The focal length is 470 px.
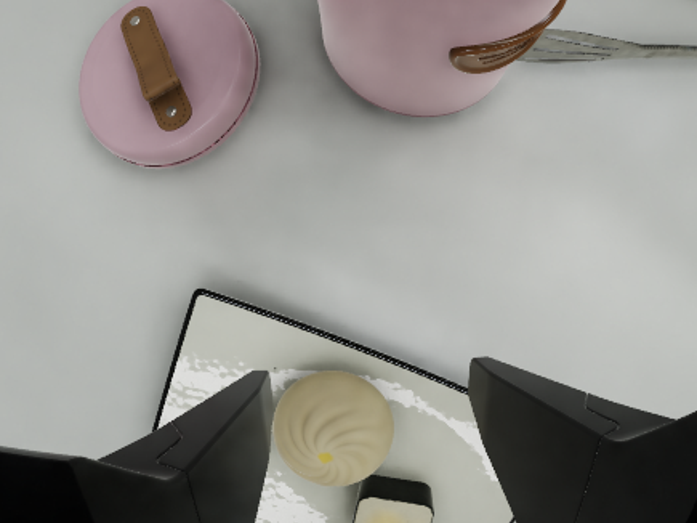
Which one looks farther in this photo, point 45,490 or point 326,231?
point 326,231

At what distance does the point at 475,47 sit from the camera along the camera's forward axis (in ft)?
0.485

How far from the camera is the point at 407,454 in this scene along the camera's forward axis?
242 millimetres

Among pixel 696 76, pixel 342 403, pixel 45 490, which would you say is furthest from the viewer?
pixel 696 76

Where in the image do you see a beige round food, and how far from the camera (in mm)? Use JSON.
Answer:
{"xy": [340, 414], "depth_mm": 202}

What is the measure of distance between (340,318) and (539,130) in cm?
15.3

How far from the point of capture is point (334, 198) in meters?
0.246

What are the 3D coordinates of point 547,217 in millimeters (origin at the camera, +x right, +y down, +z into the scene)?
(110, -25, 242)

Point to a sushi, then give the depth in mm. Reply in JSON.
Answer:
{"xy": [407, 517], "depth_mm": 218}

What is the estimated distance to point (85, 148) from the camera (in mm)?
250

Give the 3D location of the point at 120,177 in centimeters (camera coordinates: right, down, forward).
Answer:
(-13.4, -5.1, 25.0)

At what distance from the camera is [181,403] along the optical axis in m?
0.237

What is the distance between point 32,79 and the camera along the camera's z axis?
25.0 centimetres

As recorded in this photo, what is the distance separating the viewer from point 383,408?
0.705 ft

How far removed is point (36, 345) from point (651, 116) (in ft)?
1.379

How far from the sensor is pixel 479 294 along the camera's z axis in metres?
0.245

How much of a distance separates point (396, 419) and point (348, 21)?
0.194 meters

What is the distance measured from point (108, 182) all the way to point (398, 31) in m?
0.194

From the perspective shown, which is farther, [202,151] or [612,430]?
[202,151]

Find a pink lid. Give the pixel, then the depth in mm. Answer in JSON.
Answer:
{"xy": [138, 71], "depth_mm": 217}
